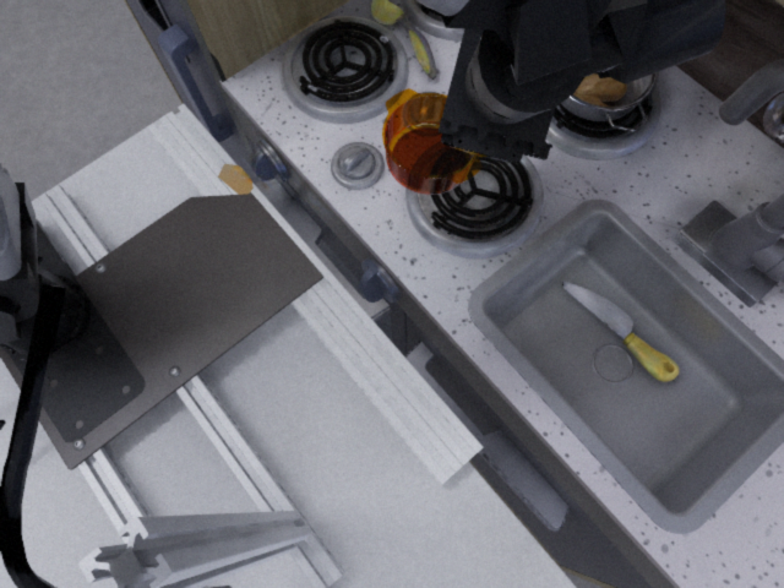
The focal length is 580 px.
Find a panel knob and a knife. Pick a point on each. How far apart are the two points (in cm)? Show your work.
Panel knob: at (375, 289), depth ≈ 59.4 cm
Knife: at (621, 319), depth ≈ 58.4 cm
Gap in the image plane ≈ 25.2 cm
Depth gap = 59.4 - 58.4 = 1.0 cm
Straight-line distance = √(gap in the image plane² + depth gap²) = √(25.2² + 1.0²) = 25.2 cm
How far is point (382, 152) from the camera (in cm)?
58.6
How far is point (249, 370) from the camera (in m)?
0.46
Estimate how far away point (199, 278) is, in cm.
46.4
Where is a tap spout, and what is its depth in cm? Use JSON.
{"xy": [752, 98], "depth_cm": 41.7}
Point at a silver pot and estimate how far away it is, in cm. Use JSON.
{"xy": [644, 83], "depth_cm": 56.8}
